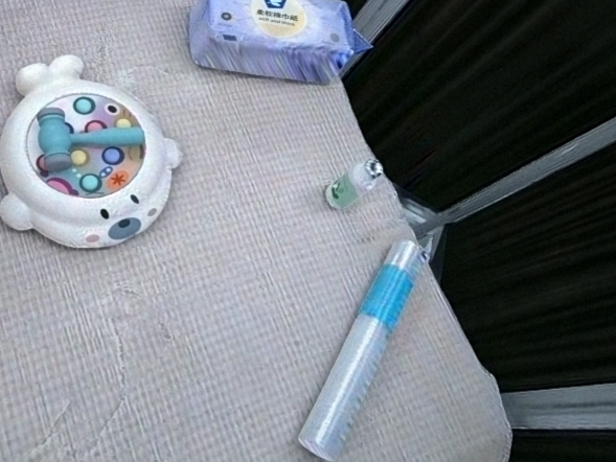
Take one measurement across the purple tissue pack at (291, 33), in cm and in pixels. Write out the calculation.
Actual size ~ 27.0 cm
Opposite edges: (190, 18), (373, 46)
Size in pixels = sqrt((373 - 190)**2 + (46 - 18)**2) = 185 px
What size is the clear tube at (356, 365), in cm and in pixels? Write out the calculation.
Actual size ~ 24.7 cm
Opposite edges: (314, 453), (402, 270)
Size in pixels = sqrt((402 - 314)**2 + (453 - 270)**2) = 203 px
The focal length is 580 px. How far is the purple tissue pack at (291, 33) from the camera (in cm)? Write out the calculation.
Distance from the camera = focal length * actual size / size in pixels = 580 * 27.0 / 185 = 84.6 cm
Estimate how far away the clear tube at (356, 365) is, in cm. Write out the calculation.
Distance from the camera = focal length * actual size / size in pixels = 580 * 24.7 / 203 = 70.6 cm
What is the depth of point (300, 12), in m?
0.821
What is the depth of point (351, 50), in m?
0.832
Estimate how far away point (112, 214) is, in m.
0.677
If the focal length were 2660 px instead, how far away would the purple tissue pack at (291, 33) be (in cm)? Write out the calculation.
Distance from the camera = focal length * actual size / size in pixels = 2660 * 27.0 / 185 = 388.2 cm
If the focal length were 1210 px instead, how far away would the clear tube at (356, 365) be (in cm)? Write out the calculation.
Distance from the camera = focal length * actual size / size in pixels = 1210 * 24.7 / 203 = 147.2 cm
